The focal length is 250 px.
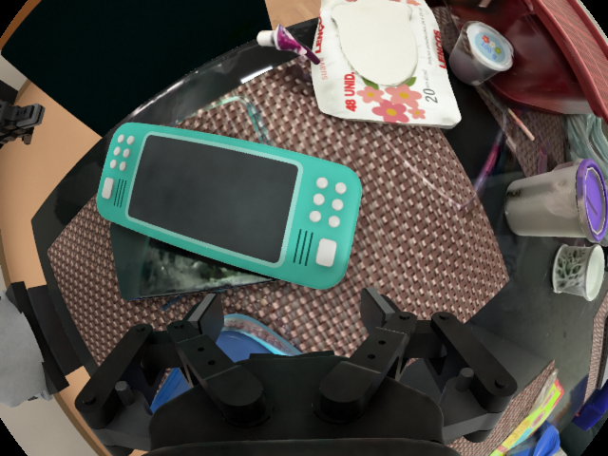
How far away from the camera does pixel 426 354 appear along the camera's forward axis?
0.09m

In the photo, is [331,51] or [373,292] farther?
[331,51]

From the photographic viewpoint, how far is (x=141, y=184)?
0.534 ft

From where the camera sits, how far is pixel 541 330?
19.3cm

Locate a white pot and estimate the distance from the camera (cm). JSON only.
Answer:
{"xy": [576, 275], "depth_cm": 15.0}

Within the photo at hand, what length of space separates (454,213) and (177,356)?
22.9 centimetres

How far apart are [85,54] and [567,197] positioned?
628 millimetres

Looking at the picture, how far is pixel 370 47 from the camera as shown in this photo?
176mm

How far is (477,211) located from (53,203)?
473 mm

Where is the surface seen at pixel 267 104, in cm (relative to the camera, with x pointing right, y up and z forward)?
(-3.2, 10.7, 19.4)

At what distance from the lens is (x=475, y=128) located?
0.20m

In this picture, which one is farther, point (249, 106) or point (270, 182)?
point (249, 106)

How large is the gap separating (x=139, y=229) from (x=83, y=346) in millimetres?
200

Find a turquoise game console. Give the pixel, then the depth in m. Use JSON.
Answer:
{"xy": [149, 181], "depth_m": 0.163}

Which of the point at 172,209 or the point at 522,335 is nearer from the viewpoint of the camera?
the point at 172,209

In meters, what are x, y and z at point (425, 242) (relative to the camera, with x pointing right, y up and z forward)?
(0.103, -0.013, 0.192)

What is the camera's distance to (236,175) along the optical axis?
0.16 metres

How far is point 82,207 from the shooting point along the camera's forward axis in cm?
19.2

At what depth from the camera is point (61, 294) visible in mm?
189
